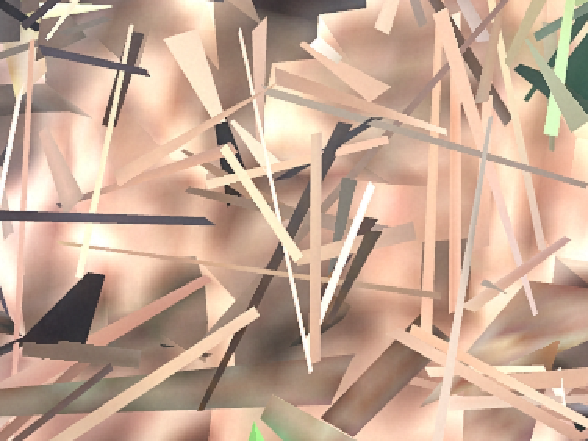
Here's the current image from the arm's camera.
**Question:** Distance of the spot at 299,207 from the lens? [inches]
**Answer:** Around 3.6 in.

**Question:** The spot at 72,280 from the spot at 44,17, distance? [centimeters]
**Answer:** I'd say 3.1 cm.

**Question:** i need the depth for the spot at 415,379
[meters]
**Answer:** The spot at 415,379 sits about 0.106 m away.

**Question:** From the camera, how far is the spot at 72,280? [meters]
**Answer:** Maybe 0.108 m.

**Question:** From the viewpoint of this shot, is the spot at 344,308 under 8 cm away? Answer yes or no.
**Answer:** no

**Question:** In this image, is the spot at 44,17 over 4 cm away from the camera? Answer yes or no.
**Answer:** yes

